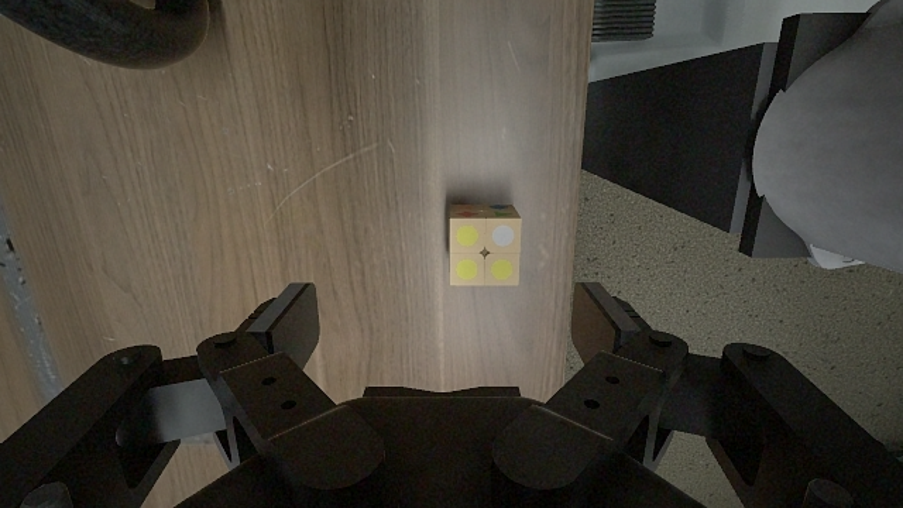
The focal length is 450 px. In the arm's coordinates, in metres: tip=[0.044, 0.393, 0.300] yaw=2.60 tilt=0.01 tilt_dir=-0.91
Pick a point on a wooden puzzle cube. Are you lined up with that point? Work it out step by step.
Wooden puzzle cube: pixel (481, 246)
Going straight down, the gripper lands at: (450, 197)
Error right in the picture ≈ 0.022 m
Error up in the picture ≈ -0.025 m
Picture right, in the arm's axes = (cos(yaw), sin(yaw)) = (cos(2.60), sin(2.60)) = (-0.857, 0.516)
Picture up, in the arm's axes = (-sin(yaw), cos(yaw)) = (-0.516, -0.857)
Move = error right · picture right + error up · picture up = 0.022 · (-0.857, 0.516) + (-0.025) · (-0.516, -0.857) = (-0.006, 0.033) m
Goal = tip + move = (0.044, 0.393) + (-0.006, 0.033) = (0.038, 0.426) m
Length of the move = √((-0.006)² + 0.033²) = 0.034 m
Lined up (within 0.02 m)? 0.034 ≥ 0.02, so no
